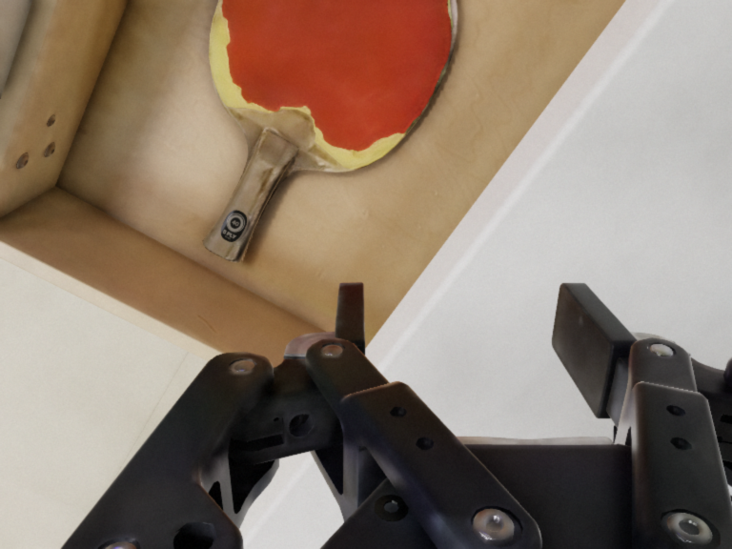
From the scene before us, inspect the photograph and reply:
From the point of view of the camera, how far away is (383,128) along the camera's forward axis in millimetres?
392

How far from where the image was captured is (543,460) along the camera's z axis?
9.5cm

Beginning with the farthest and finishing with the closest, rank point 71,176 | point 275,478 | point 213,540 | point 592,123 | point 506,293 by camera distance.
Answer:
point 71,176 → point 275,478 → point 506,293 → point 592,123 → point 213,540

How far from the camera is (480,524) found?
72mm

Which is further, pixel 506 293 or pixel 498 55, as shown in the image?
pixel 498 55

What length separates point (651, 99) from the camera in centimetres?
23.3

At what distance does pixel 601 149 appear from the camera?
9.56 inches

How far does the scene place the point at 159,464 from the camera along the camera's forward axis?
0.292 ft

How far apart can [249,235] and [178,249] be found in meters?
0.068

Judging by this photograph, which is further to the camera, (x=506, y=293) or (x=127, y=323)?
(x=127, y=323)

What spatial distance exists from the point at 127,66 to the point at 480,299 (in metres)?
0.292

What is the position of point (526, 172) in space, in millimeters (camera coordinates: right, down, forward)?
(72, -45, 252)

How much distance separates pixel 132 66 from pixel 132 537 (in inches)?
15.04

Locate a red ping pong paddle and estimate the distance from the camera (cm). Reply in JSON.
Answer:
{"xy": [342, 96], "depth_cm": 38.3}

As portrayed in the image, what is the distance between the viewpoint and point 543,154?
0.246 m

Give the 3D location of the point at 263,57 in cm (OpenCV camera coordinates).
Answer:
(-6.7, -14.3, 37.2)

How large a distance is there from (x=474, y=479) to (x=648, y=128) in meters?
0.210

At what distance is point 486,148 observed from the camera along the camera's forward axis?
16.07 inches
